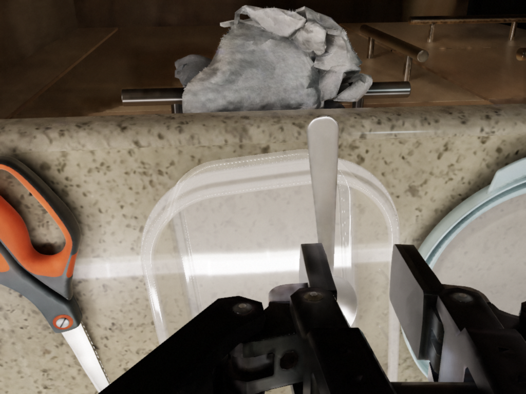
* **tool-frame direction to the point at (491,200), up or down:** down
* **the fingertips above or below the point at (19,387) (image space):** above
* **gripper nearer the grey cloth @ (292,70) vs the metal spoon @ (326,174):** the metal spoon
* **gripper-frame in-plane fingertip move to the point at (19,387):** 19.9 centimeters left, 14.9 centimeters down
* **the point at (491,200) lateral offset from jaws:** 10.7 centimeters right
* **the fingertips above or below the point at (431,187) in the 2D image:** below
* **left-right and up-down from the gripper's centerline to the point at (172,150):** 8.3 centimeters left, 1.9 centimeters up
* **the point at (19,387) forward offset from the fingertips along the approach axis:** 13.0 centimeters
